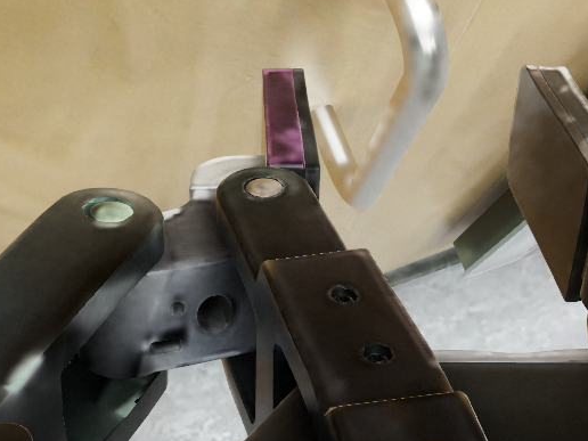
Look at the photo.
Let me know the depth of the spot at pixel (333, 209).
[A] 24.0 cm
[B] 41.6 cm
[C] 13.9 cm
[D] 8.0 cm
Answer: B
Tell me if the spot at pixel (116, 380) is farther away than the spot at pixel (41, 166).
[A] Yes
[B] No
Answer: B
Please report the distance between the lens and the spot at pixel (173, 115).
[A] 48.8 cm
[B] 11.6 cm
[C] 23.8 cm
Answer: C
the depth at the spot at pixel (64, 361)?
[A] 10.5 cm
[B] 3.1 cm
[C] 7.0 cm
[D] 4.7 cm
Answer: A
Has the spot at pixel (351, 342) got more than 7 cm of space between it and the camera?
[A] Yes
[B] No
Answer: A
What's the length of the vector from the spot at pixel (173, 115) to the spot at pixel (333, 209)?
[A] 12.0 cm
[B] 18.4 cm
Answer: B
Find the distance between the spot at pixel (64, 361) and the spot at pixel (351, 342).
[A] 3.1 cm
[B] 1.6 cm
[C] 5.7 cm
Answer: A
